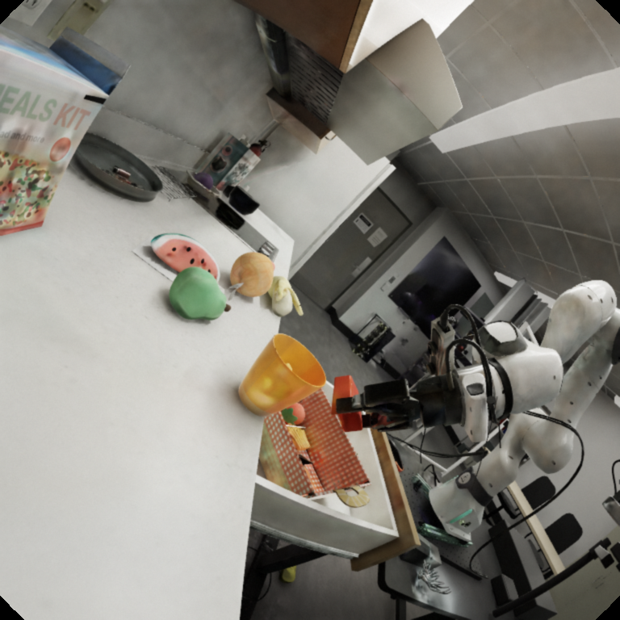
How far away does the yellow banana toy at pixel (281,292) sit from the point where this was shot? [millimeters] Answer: 591 millimetres
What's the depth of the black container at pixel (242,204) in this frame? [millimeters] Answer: 1133 millimetres
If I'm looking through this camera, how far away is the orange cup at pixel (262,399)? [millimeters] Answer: 302 millimetres
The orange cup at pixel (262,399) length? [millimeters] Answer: 103 millimetres
